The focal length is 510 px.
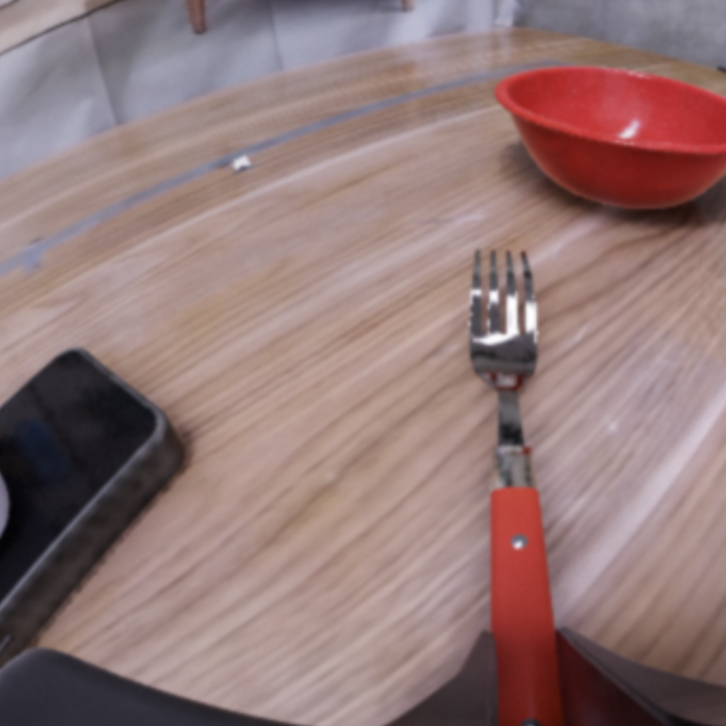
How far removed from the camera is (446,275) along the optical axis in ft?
0.732

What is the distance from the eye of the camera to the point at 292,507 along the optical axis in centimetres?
15.3

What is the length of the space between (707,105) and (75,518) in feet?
1.280

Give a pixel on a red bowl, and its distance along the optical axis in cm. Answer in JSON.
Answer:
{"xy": [612, 158], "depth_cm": 20.0}

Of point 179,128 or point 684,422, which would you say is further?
point 179,128

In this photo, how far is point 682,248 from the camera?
214mm

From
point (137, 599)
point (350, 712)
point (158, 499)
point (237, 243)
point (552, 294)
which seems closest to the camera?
point (350, 712)

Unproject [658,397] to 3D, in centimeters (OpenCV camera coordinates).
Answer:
(10.3, 1.5, 15.6)

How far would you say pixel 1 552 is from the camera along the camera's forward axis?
4.99 inches

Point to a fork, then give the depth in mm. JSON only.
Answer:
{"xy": [520, 582], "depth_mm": 115}

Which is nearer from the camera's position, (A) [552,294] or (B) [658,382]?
(B) [658,382]

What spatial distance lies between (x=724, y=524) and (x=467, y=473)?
0.268 feet

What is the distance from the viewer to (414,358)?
0.622 ft

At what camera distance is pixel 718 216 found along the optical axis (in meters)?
0.230

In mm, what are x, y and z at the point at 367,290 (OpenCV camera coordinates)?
(2, -32, 223)

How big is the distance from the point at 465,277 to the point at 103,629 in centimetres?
19.7

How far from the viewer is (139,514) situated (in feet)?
0.506

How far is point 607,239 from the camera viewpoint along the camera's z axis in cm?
22.7

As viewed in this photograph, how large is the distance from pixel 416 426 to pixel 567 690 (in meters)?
0.097
